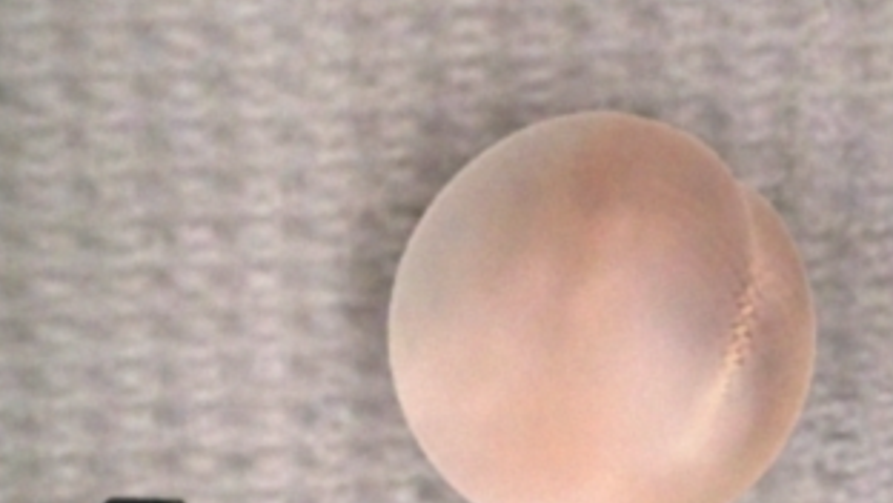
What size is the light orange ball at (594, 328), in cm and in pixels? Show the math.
Real size ~ 5.9 cm
Edge pixels: (448, 183), (751, 485)
Size in the image = sqrt((751 - 448)**2 + (485 - 183)**2) = 428 px
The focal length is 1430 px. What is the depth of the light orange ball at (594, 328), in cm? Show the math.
Distance = focal length * real size / size in the image = 1430 * 5.9 / 428 = 19.7 cm
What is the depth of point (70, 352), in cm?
24.3
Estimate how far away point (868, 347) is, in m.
0.24
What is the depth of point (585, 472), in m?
0.19
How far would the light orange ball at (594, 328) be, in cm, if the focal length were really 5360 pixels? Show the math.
Distance = focal length * real size / size in the image = 5360 * 5.9 / 428 = 73.9 cm
